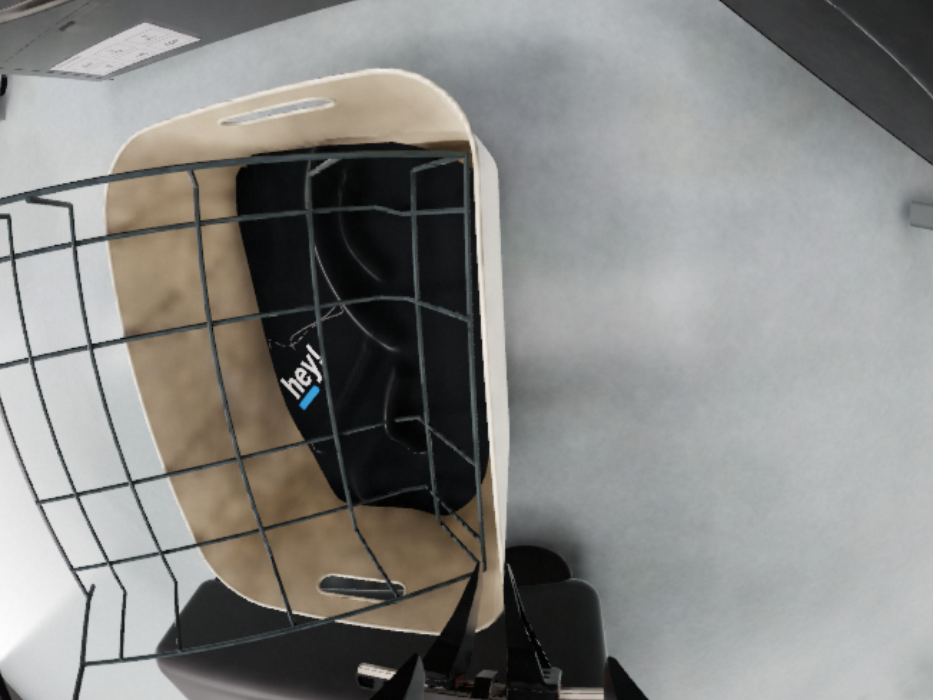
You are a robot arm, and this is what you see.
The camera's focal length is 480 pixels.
Identify the one nearer the gripper fingertips: the wire rack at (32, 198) or the surface at (211, 199). The wire rack
Sideways and up-down adjustment to point the claw at the surface at (701, 292)? Right: 17.5 cm; up: 3.6 cm
How far should the hand move laterally to line up with the surface at (271, 583)? Left: 21.8 cm
